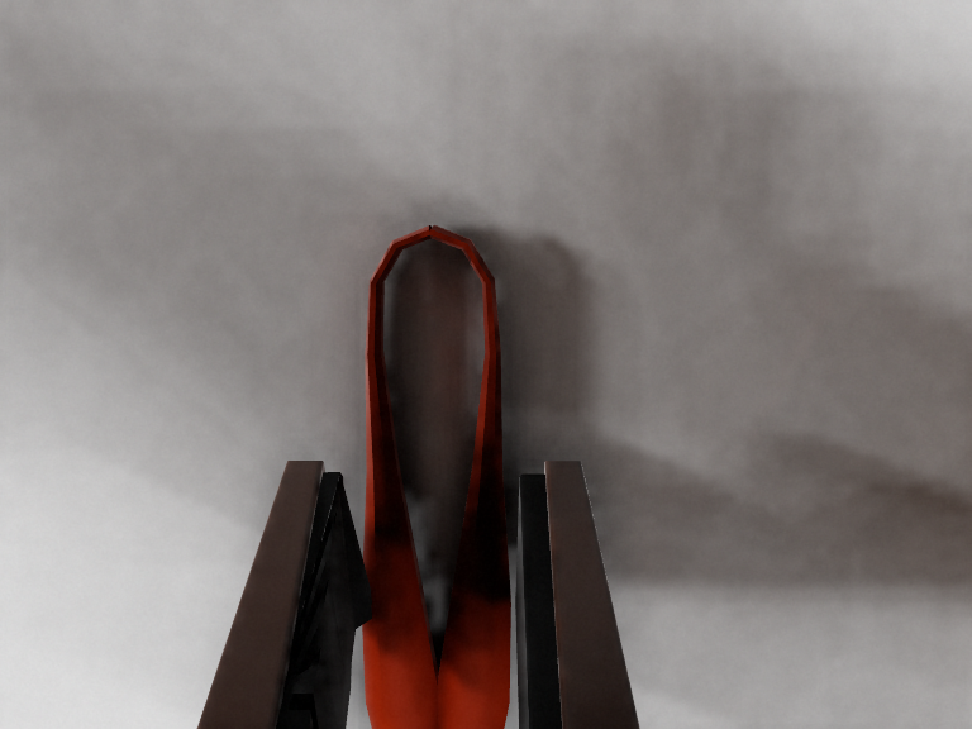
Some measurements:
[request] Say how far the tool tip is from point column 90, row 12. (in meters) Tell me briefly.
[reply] roughly 0.081 meters
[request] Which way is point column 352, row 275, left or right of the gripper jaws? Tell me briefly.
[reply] Point column 352, row 275? left.
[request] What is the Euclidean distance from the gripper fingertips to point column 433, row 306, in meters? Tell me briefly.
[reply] Something like 0.031 meters.
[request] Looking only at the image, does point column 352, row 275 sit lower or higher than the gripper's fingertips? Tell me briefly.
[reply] Point column 352, row 275 is higher in the image.
